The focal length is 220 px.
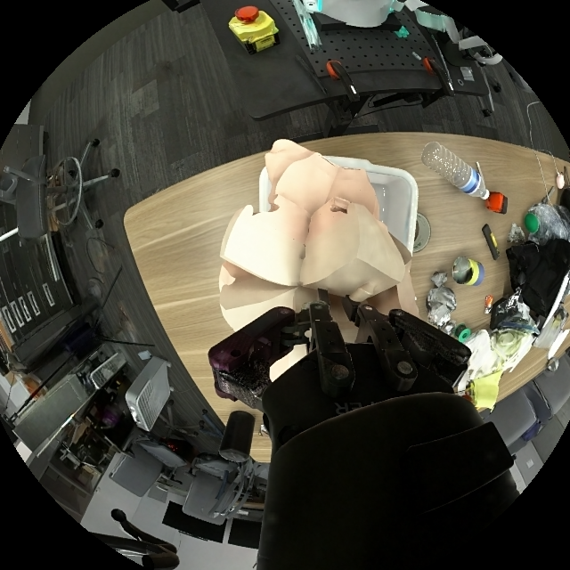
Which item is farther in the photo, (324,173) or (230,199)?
(230,199)

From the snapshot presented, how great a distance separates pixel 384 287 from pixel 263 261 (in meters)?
0.09

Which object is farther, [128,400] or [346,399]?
[128,400]

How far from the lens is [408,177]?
28.8 centimetres

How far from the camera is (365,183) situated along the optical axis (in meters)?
0.16

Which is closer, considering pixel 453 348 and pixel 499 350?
pixel 453 348

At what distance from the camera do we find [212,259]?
469mm

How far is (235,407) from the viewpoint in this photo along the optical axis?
66.3cm

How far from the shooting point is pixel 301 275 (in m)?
0.17

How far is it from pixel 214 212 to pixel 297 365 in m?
0.42

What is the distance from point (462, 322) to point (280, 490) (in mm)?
702

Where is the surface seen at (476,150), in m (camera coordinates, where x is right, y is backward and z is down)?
(0.475, -0.315, -0.333)

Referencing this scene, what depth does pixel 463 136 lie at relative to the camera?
0.31m

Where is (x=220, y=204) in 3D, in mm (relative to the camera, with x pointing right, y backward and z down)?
(-136, -422, -169)

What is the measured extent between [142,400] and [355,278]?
5.624 ft

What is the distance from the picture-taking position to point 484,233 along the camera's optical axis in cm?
38.3

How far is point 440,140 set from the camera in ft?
1.07
